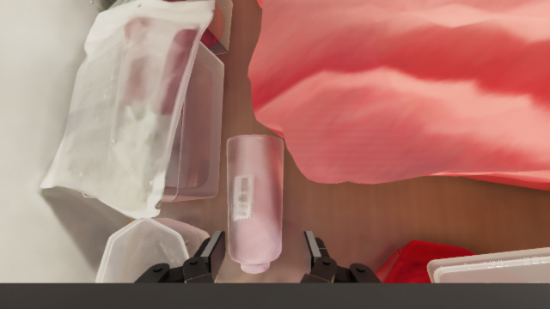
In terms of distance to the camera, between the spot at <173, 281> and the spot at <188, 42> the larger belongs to the spot at <188, 42>.
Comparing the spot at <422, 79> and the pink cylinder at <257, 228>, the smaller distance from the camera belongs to the spot at <422, 79>.
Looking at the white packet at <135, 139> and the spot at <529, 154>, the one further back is the white packet at <135, 139>.
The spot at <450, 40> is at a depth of 9.3 cm.
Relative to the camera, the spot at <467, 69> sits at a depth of 9.5 cm.
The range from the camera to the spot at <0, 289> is 1.8 cm.
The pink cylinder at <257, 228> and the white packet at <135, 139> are 12.1 cm apart.
